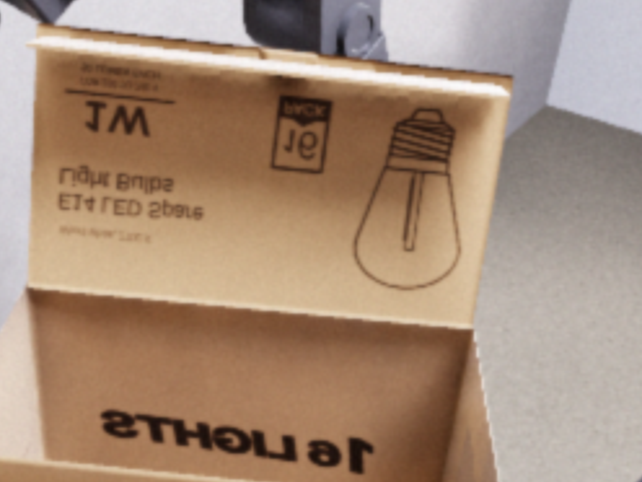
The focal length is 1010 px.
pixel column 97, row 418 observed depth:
14.6 in
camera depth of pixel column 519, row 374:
76.6 in
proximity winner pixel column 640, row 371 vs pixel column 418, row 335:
pixel column 418, row 335
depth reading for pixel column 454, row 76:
12.4 in
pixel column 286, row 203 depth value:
13.0 in
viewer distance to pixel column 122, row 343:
13.9 in
